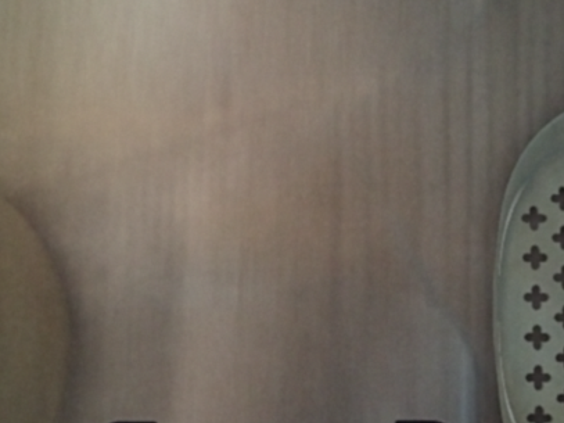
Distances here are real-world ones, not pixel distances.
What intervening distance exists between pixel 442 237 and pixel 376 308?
0.105ft

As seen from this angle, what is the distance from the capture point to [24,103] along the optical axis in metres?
0.240

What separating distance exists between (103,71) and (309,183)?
8.2cm

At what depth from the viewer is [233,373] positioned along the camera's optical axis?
0.750 feet

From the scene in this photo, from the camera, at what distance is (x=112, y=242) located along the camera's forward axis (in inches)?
9.22

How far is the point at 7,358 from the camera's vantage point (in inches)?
6.91

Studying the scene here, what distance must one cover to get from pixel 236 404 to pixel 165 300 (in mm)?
42

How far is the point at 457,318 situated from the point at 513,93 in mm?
77

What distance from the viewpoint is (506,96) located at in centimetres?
23.7

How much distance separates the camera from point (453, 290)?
0.230 metres

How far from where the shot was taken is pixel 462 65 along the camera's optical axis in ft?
0.782

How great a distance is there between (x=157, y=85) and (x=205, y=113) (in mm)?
20

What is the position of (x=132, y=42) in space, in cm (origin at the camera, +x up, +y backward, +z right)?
(5.9, -24.2, -5.2)

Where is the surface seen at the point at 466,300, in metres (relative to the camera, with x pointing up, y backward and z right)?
(-0.029, -0.230, 0.060)

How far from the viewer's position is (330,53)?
0.240 meters

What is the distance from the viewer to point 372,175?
0.771ft

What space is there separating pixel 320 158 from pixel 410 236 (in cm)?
3.9

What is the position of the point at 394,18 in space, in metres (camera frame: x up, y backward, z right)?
(0.065, -0.241, 0.038)
